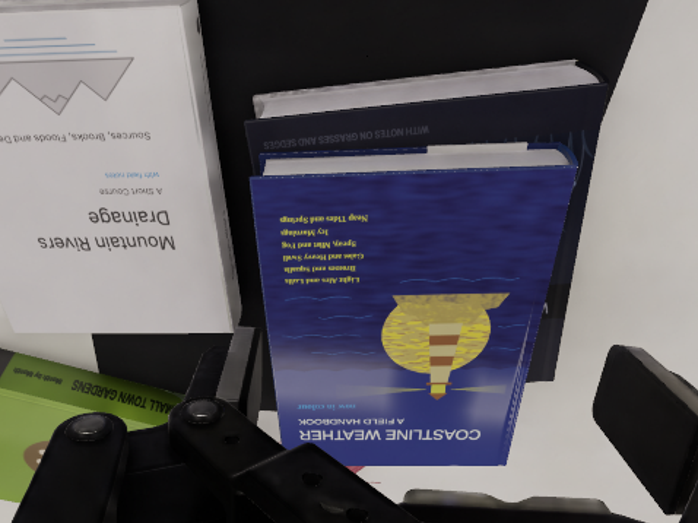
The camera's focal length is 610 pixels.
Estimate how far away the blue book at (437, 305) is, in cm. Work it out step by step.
Actual span ≈ 18.1 cm
Opposite edges: (265, 312), (544, 302)
Apparent span = √((544 − 265)² + (312 − 302)²) = 279 px
Distance = focal length × actual span ÷ apparent span = 610 × 18.1 ÷ 279 = 39.6 cm
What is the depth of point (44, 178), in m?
0.402
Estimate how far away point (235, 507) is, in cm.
9.2
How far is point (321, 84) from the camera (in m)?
0.393
